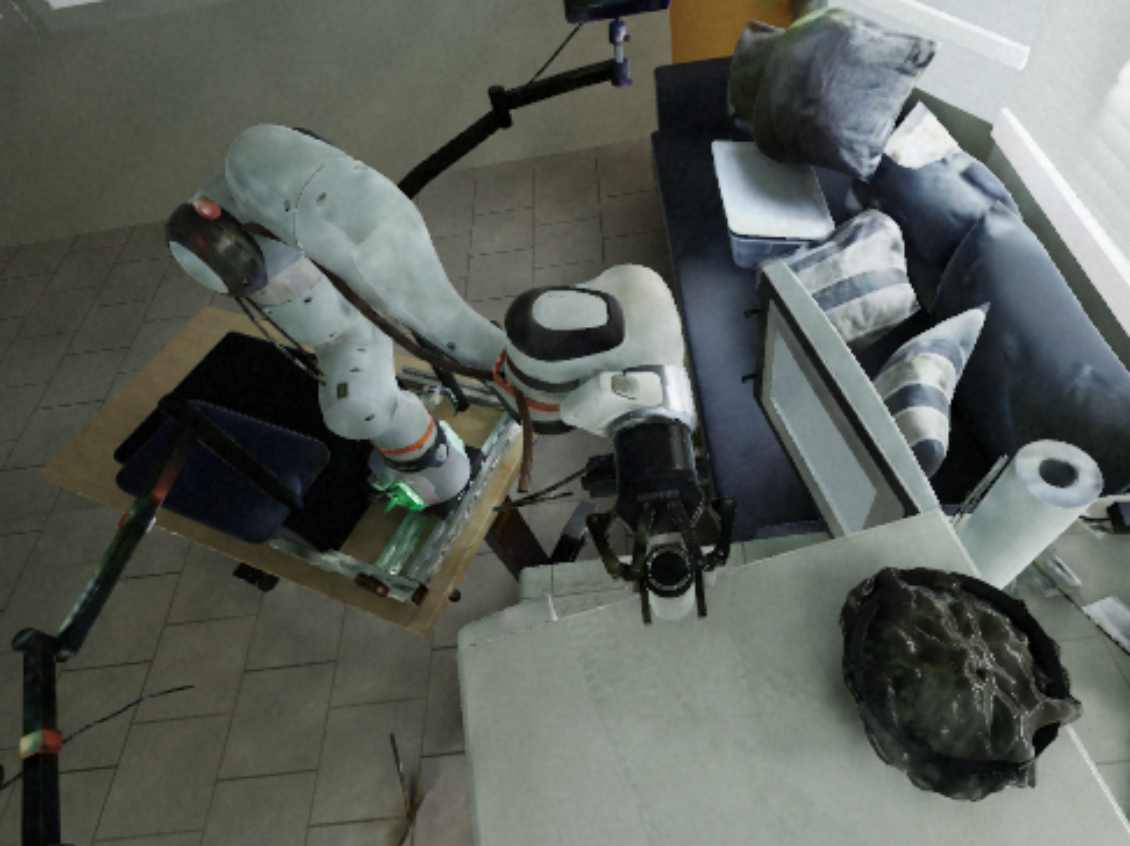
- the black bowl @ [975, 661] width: 0.17 m
